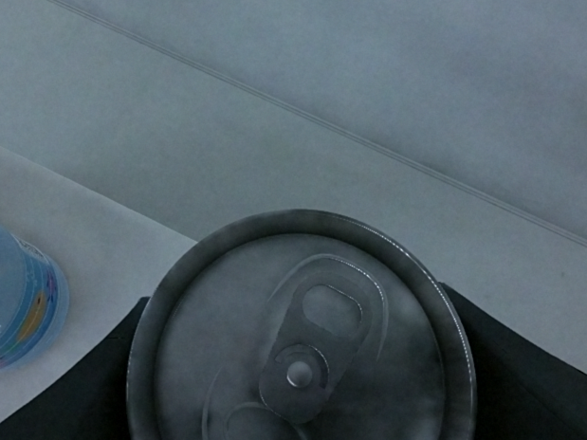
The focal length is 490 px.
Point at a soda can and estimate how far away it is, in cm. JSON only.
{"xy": [313, 336], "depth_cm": 8.0}
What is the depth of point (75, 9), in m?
0.52
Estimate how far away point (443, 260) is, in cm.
42.1
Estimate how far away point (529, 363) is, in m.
0.08
